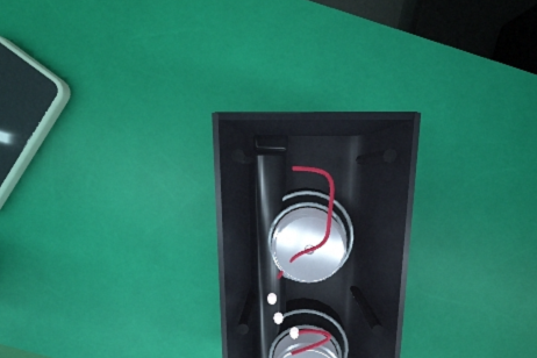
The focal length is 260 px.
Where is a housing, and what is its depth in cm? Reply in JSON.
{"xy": [331, 351], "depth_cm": 15.9}
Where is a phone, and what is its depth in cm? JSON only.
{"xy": [0, 128], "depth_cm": 22.6}
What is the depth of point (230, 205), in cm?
13.7
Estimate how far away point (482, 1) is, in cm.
64.3
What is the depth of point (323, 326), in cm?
17.5
